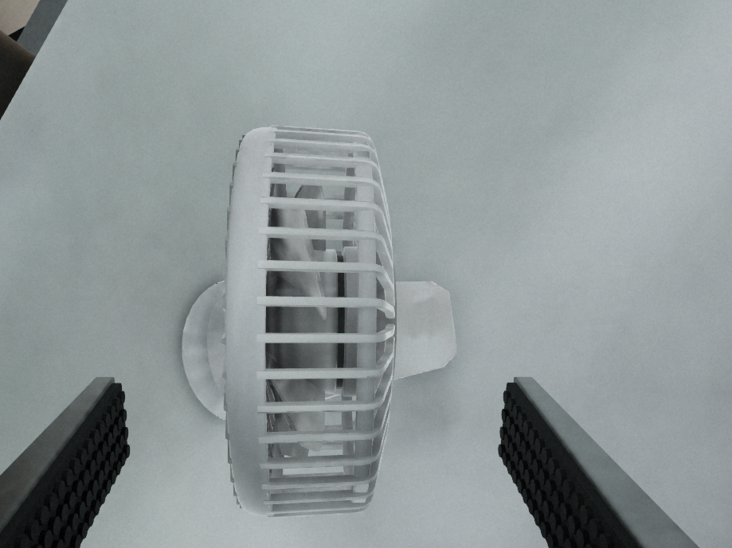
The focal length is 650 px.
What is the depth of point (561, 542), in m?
0.119
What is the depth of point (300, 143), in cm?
19.1
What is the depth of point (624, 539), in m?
0.098
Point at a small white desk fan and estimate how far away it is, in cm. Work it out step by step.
Location: (308, 351)
Endpoints: (269, 517), (375, 150)
Apparent size = sqrt((375 - 269)**2 + (517 - 150)**2) = 382 px
Real size ~ 11.3 cm
Depth = focal length * real size / apparent size = 650 * 11.3 / 382 = 19.2 cm
